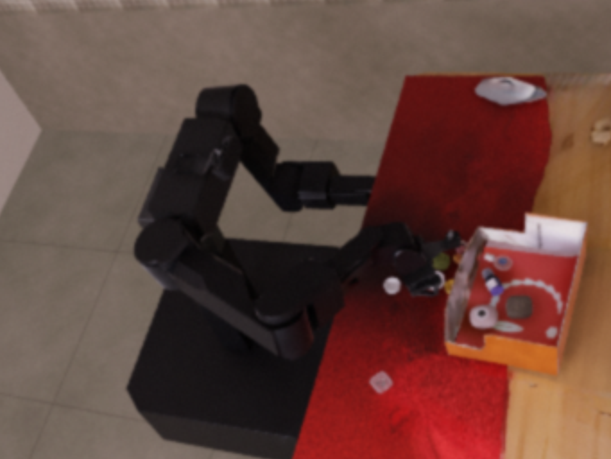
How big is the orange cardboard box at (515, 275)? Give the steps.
Actual size: about 31.1 cm
Edge pixels: (499, 363), (528, 213)
Size in the image = sqrt((528 - 499)^2 + (363 - 213)^2) = 153 px
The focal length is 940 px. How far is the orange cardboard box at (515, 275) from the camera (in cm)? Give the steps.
Distance from the camera = focal length * actual size / size in the image = 940 * 31.1 / 153 = 191.1 cm
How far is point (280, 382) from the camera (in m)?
2.582
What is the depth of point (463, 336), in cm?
193.2
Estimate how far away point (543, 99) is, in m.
2.177
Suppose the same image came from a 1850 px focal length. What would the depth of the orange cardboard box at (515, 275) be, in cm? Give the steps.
Distance from the camera = focal length * actual size / size in the image = 1850 * 31.1 / 153 = 376.0 cm
